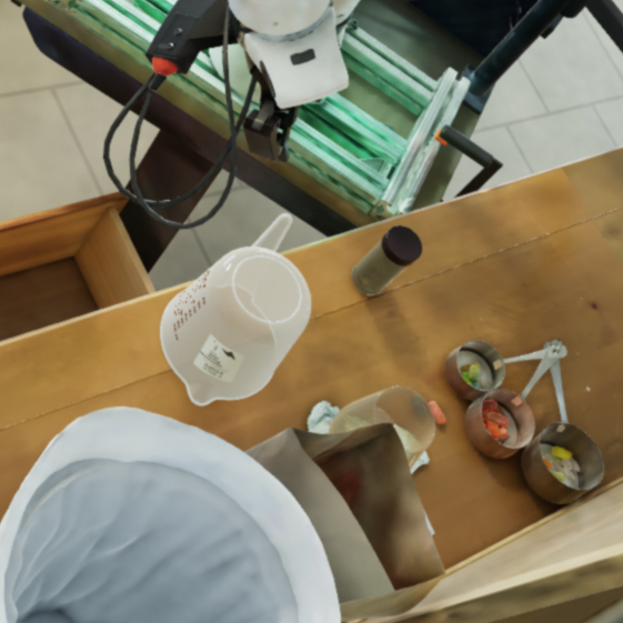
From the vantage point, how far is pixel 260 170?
5.542ft

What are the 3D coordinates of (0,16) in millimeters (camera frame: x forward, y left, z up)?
(2520, 593, 563)

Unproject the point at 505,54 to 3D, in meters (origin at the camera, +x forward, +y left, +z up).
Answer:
(1.758, -0.258, 0.340)

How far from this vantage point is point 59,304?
184.3 centimetres

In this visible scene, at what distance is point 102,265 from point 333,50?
796 millimetres

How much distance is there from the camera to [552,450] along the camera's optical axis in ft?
4.903

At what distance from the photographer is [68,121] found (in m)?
2.482

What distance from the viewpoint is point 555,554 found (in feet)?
3.462

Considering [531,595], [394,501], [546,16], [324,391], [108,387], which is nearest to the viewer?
[531,595]

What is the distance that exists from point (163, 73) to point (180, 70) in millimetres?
15

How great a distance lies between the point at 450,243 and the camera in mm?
1572

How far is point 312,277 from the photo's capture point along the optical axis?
1.461 metres

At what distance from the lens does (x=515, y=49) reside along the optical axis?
1744 mm

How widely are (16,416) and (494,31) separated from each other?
3.084 ft

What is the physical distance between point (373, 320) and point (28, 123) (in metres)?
1.190

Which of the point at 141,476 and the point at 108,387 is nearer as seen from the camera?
the point at 141,476

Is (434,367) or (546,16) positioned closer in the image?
(434,367)
